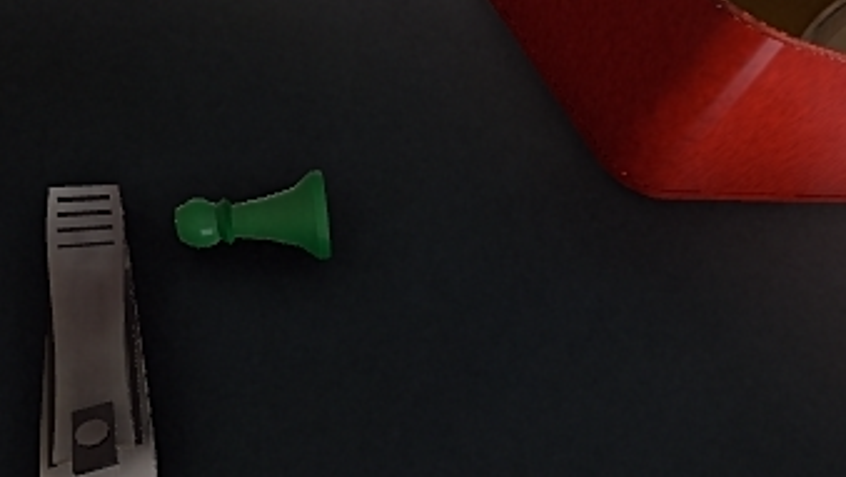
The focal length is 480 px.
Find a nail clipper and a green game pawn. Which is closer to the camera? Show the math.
Nail clipper: at (103, 380), depth ~ 6.5 cm
Green game pawn: at (305, 228), depth ~ 8.9 cm
Depths: 6.5 < 8.9
Closer to the camera: nail clipper
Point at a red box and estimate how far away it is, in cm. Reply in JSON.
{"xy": [700, 116], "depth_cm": 13.8}
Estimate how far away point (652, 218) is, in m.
0.154
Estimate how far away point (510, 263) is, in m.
0.119
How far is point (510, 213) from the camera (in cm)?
13.1
